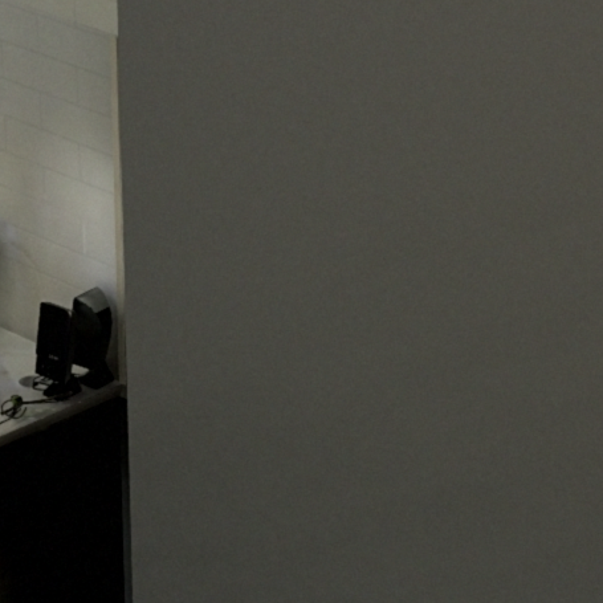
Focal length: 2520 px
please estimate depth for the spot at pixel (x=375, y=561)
That's 5.42 meters.

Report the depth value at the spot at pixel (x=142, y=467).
The camera is 5.80 meters from the spot at pixel (x=142, y=467).

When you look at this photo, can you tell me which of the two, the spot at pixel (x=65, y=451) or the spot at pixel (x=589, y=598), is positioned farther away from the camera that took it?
The spot at pixel (x=589, y=598) is further.

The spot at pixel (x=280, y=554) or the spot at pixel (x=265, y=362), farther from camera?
That would be the spot at pixel (x=265, y=362).

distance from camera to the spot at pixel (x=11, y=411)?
I'd say 4.41 meters.

